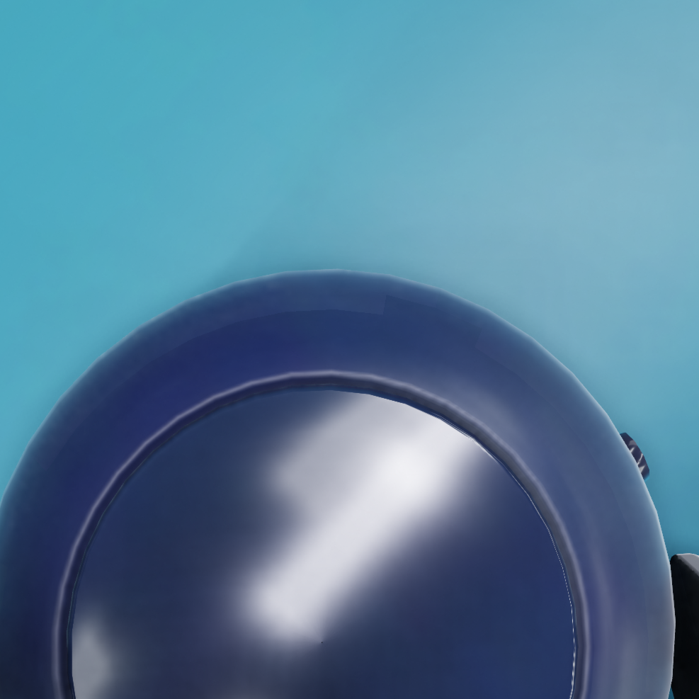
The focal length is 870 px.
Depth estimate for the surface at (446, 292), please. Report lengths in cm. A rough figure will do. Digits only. 10
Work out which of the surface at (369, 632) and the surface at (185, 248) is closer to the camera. surface at (369, 632)
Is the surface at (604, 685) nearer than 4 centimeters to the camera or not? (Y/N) N.
